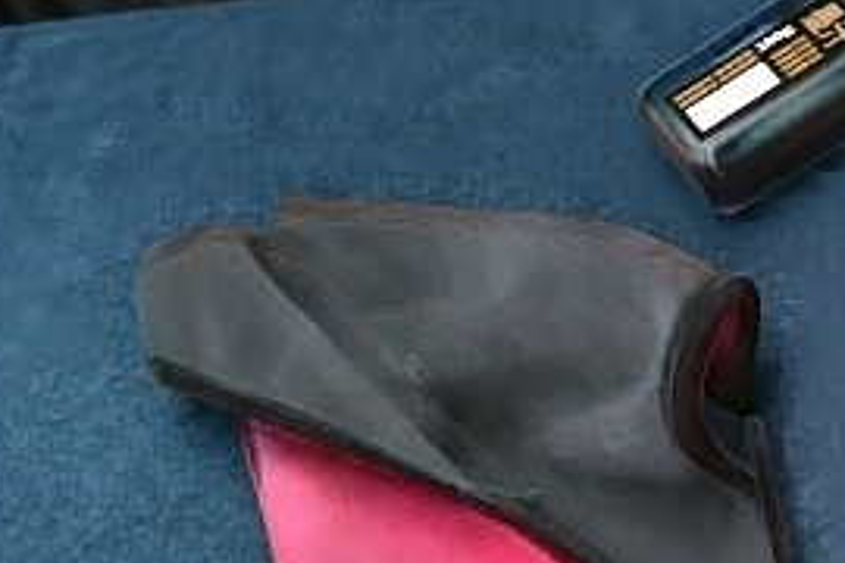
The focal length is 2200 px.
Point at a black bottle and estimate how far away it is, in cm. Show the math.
Position in the image: (824, 64)
Edge pixels: (729, 25), (816, 161)
Size in pixels = √((816 - 729)² + (161 - 25)²) = 161 px
Real size ≈ 5.5 cm
Depth = focal length · real size / size in pixels = 2200 · 5.5 / 161 = 75.2 cm
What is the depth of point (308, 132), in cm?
83.6
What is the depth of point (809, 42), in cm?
71.8
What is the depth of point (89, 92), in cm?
89.6
